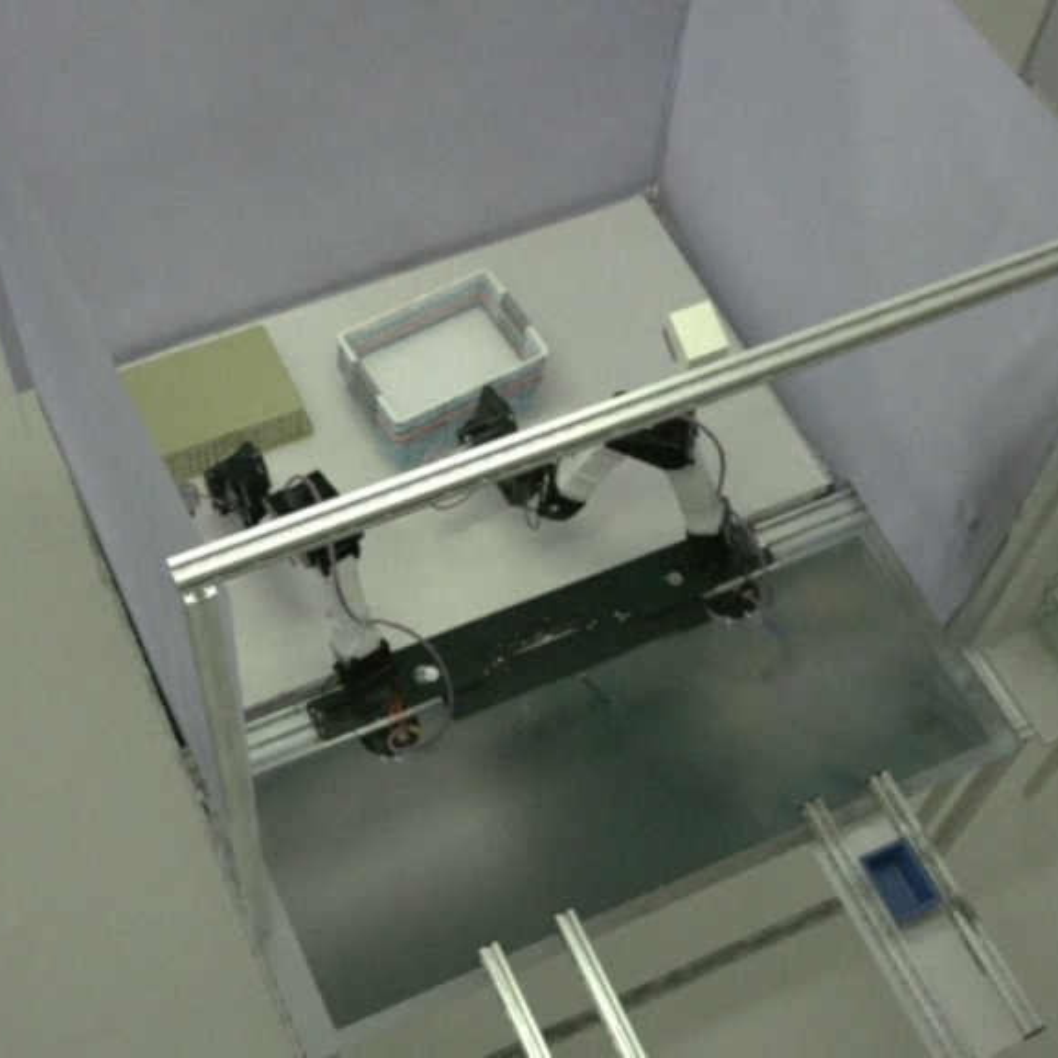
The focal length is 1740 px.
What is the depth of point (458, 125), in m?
2.932
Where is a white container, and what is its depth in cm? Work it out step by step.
Pixel: (474, 342)
Opposite edges: (364, 383), (521, 309)
Apparent span = sqrt((521 - 364)^2 + (383 - 309)^2) = 174 px
True span: about 30.4 cm
Distance from the camera = focal length * true span / apparent span = 1740 * 30.4 / 174 = 304.0 cm
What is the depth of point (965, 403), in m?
2.560
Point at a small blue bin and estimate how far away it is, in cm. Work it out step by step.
Pixel: (902, 873)
Opposite edges: (881, 847), (920, 911)
Apparent span = sqrt((920 - 881)^2 + (911 - 847)^2) = 75 px
True span: about 10.8 cm
Distance from the camera = focal length * true span / apparent span = 1740 * 10.8 / 75 = 250.6 cm
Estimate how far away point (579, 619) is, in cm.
281.2
